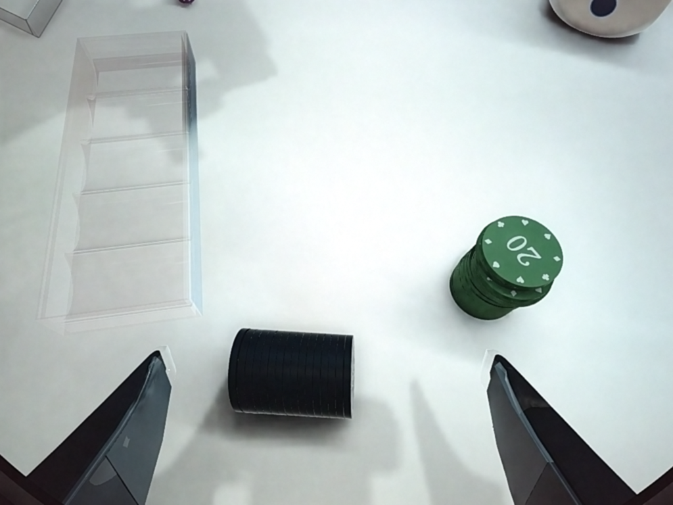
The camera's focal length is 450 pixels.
- the green chips near <459, 283> distance to camera: 240 mm
- nearer the camera, the spot at <125, 449> or the stacked green chip near <522, 251>: the spot at <125, 449>
- more remote of the clear plastic tray near <89, 277> and the black chips near <297, 369>: the clear plastic tray
- camera range to the spot at <429, 202>: 288 mm
- the spot at <570, 233> depth estimate: 282 mm
- the spot at <635, 319> depth value: 256 mm
- the spot at <566, 234> distance from viewpoint: 281 mm
- depth to the spot at <225, 185>: 289 mm
